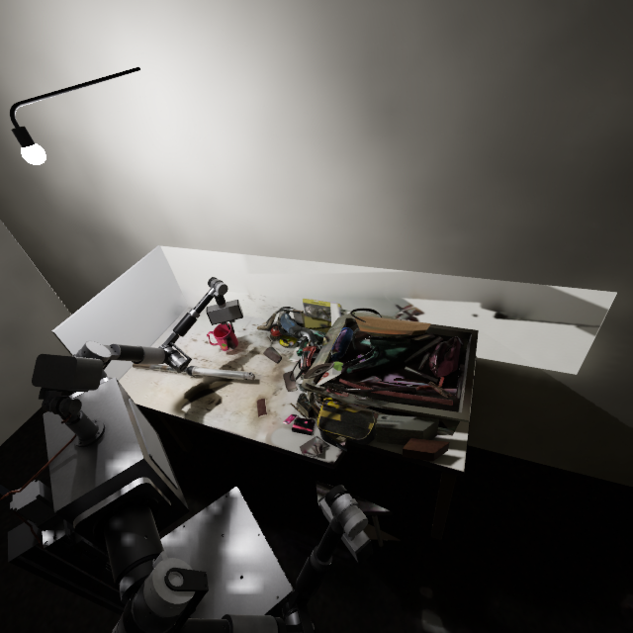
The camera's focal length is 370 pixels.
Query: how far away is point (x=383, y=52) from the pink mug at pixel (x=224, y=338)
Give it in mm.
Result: 1292 mm
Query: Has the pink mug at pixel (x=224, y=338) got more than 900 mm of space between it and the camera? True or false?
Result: True
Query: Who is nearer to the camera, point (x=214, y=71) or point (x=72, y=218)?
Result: Point (x=214, y=71)
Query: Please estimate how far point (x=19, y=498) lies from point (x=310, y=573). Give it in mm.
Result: 679 mm
